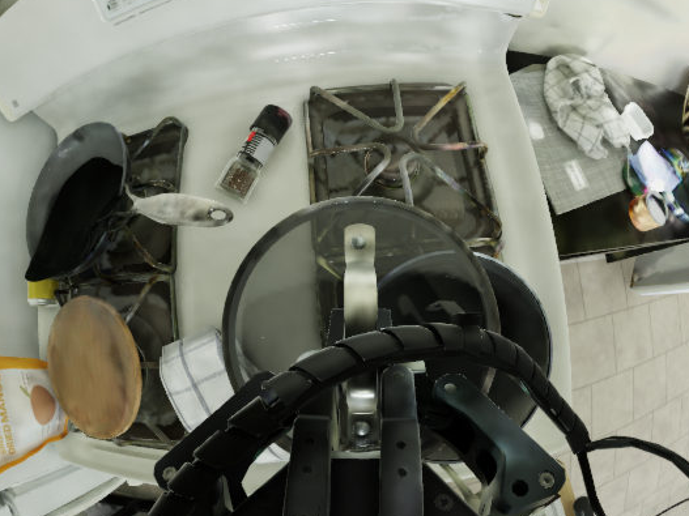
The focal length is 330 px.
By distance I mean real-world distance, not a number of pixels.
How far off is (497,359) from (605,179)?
68.5 cm

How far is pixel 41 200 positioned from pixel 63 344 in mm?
207

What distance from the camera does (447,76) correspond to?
0.399 m

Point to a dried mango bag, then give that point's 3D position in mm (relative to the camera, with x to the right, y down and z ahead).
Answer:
(33, 405), at (-415, 182, 262)

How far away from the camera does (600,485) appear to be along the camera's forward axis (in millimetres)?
1005

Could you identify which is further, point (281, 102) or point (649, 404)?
point (649, 404)

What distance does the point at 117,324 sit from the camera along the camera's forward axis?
310mm

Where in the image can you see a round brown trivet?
(97, 369)

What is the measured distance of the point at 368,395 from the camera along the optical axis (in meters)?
0.140

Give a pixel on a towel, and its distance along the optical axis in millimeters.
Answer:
(571,109), 537 millimeters

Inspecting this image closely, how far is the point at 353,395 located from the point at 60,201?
47.6cm

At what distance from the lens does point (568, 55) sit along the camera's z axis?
0.553 metres

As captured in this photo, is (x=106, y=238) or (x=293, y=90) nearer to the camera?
(x=106, y=238)

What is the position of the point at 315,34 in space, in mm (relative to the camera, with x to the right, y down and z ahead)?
(-43, -292, 361)

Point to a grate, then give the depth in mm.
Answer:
(432, 166), 337 mm

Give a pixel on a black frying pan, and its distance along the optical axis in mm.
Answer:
(200, 208), 256 mm

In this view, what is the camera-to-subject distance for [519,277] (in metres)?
0.227

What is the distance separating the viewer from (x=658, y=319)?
45.04 inches

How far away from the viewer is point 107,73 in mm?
345

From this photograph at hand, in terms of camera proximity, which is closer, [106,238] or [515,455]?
[515,455]

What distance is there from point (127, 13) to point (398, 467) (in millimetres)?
447

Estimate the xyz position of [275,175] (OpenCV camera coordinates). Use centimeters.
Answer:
(-8.4, -9.9, 38.1)
